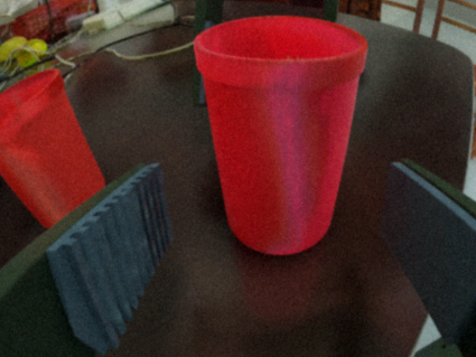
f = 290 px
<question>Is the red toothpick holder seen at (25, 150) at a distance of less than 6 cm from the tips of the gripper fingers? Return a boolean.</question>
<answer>False</answer>
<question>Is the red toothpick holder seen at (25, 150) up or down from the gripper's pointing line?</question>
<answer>Up.</answer>
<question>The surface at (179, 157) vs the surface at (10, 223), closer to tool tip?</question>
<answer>The surface at (179, 157).</answer>
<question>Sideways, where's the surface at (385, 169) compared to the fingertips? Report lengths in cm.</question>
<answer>6.2 cm right.</answer>
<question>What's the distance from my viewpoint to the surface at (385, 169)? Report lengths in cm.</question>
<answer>14.5 cm.</answer>
